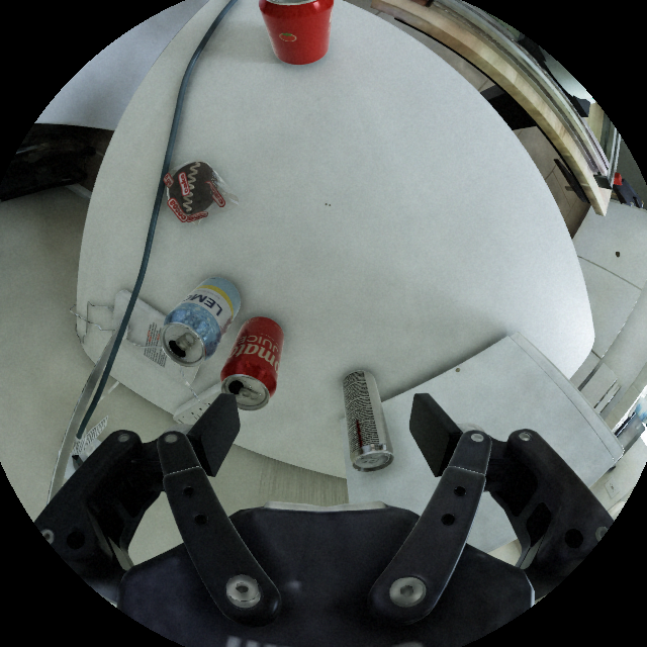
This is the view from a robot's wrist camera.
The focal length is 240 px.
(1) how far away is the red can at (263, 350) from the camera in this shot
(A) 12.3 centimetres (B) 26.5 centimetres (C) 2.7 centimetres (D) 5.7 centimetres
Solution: B
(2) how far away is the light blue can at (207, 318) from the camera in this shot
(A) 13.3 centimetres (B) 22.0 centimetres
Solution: B
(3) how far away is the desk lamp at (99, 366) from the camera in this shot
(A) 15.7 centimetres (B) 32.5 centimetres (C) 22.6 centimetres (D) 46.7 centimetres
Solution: C
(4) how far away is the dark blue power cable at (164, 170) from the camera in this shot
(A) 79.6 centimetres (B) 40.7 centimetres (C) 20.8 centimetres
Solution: C
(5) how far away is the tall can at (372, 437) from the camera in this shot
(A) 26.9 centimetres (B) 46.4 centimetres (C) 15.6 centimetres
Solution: A
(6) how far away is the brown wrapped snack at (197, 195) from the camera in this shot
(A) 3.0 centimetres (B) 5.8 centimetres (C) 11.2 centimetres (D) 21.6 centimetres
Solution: D
